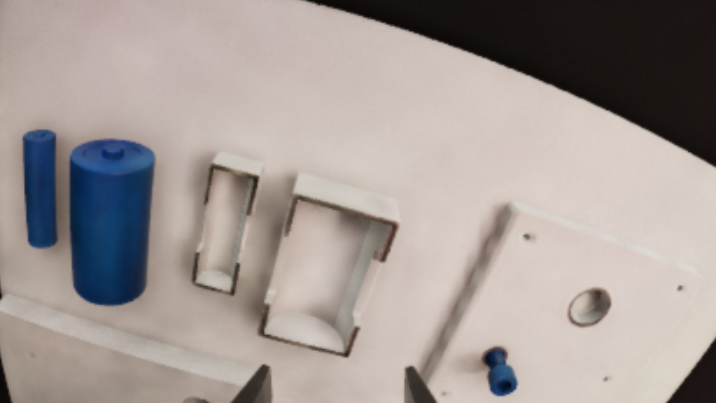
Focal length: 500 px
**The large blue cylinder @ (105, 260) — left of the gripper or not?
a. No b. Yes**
b

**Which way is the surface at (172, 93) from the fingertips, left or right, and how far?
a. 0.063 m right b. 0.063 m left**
b

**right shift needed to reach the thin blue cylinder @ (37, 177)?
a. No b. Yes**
a

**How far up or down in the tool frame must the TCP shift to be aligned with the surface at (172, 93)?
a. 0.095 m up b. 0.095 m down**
a

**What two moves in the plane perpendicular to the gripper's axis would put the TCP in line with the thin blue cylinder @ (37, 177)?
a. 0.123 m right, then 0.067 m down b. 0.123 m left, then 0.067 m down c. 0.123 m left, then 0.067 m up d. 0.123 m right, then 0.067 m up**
c

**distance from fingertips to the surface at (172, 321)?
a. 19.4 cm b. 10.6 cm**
b

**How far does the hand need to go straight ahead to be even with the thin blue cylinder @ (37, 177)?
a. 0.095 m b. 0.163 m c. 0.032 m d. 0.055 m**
c

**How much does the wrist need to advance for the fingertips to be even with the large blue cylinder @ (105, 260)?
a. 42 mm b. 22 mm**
b

